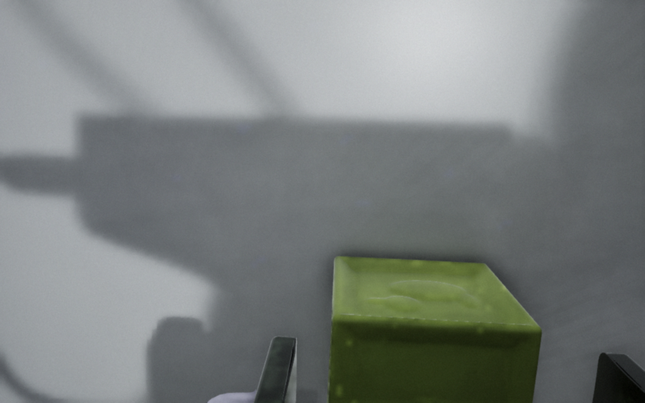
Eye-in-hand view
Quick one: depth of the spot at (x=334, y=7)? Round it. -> Estimated at 0.17 metres.
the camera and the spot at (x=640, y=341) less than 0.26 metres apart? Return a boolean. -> true
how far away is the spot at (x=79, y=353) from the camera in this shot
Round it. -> It's 0.20 metres away.
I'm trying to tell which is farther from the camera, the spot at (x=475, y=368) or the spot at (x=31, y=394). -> The spot at (x=31, y=394) is the more distant one.
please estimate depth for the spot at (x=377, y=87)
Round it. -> The depth is 0.18 metres.
